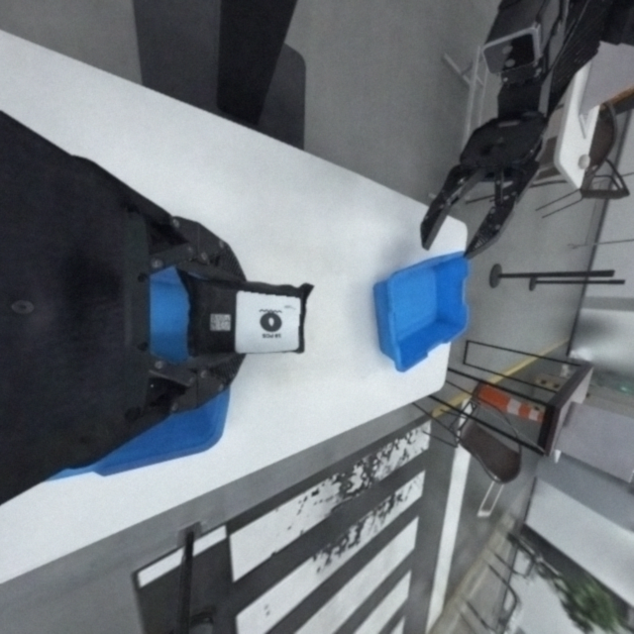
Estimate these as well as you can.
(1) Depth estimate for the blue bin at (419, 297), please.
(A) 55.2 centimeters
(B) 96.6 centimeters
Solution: A
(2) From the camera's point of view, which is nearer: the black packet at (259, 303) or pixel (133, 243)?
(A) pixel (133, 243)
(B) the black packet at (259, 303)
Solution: A
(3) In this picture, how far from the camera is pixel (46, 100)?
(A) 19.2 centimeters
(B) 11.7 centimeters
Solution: A
